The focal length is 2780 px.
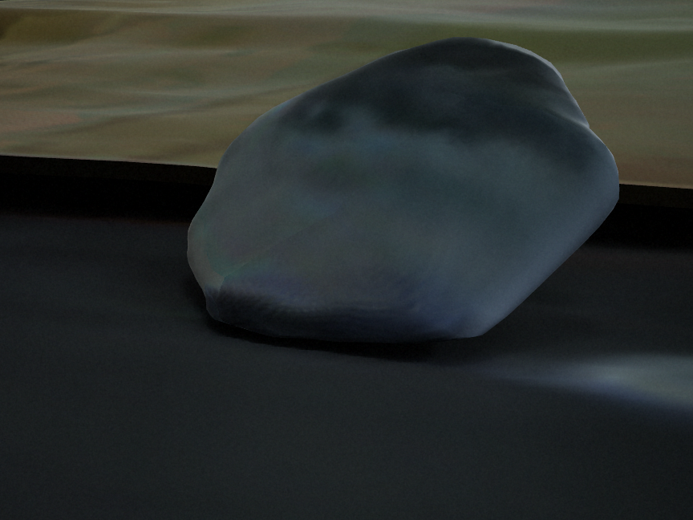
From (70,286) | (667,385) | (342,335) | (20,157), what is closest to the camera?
(667,385)

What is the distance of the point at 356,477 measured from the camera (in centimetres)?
38.0

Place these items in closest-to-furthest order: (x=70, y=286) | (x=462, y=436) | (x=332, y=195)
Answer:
(x=462, y=436)
(x=332, y=195)
(x=70, y=286)

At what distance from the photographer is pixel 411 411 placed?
0.421 meters

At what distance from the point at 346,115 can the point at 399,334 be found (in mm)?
81

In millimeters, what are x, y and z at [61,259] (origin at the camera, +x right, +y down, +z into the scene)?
(-59, 0, 572)

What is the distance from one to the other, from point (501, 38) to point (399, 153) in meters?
0.387

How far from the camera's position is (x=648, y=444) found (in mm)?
396

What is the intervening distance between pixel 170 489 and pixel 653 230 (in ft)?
0.772

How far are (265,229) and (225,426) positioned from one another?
0.101 metres

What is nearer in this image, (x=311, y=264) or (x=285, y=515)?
(x=285, y=515)

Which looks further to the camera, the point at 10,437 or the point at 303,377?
the point at 303,377

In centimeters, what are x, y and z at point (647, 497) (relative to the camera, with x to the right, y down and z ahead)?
(4.0, 3.1, 36.6)

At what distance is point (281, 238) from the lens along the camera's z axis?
0.504m

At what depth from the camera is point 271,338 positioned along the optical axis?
482 millimetres

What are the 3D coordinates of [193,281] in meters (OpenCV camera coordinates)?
(-0.030, 0.004, 0.542)

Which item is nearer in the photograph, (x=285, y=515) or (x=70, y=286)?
(x=285, y=515)

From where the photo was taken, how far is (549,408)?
421 millimetres

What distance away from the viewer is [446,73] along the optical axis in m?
0.528

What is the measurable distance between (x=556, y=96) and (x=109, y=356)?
101 mm

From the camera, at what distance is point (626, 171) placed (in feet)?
1.935

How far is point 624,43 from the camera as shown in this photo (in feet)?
2.852

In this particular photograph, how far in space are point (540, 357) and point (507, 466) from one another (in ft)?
0.253
